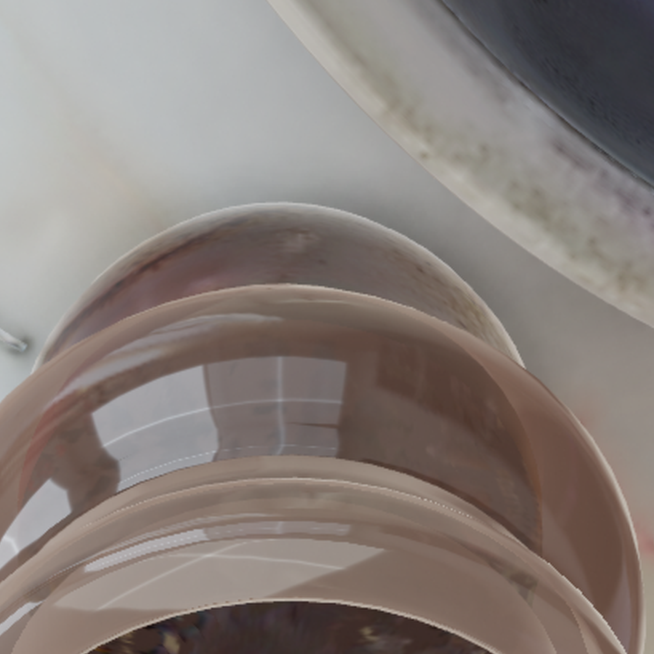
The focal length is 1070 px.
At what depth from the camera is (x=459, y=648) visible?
0.472 ft

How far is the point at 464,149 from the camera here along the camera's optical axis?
0.11m

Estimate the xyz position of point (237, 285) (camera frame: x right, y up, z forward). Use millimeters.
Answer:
(-11, 5, 138)

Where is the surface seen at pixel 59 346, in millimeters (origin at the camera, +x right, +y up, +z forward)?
(-38, -3, 151)

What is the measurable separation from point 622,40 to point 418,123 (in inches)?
2.04

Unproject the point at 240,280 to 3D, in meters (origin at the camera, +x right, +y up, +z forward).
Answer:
(-0.011, 0.006, 0.139)

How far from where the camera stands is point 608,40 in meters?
0.14

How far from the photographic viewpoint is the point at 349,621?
14.1 centimetres

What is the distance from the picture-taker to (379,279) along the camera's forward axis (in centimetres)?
14.4

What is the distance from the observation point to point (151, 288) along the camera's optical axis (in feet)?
0.47

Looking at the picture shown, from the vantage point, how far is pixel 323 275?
0.461 feet

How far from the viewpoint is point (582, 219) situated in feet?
0.37

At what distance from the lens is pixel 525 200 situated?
0.367 ft

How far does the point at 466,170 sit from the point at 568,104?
1.5cm

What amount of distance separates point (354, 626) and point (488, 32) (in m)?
0.08
